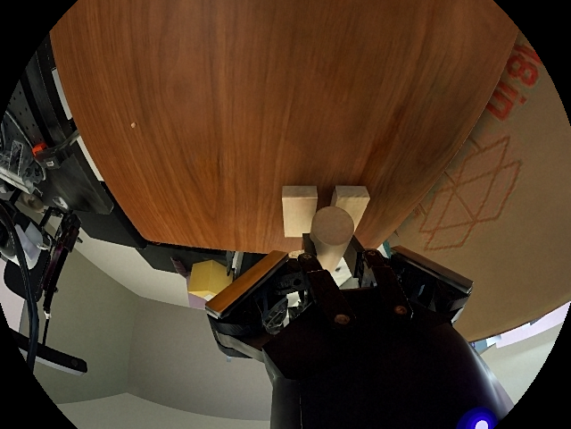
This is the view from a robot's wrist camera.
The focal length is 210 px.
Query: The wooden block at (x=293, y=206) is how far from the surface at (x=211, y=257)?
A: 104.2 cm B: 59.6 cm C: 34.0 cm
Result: A
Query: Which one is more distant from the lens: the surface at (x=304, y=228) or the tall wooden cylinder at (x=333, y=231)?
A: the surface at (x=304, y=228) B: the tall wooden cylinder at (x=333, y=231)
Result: A
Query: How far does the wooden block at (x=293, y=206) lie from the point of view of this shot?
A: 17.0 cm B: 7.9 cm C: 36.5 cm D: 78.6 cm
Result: A
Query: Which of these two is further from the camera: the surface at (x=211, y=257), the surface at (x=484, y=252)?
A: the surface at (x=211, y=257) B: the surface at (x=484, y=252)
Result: A
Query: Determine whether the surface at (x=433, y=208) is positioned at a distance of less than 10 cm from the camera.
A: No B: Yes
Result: A
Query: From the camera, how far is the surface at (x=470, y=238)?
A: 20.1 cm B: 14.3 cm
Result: B
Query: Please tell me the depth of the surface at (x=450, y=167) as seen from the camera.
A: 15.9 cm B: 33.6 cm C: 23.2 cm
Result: A
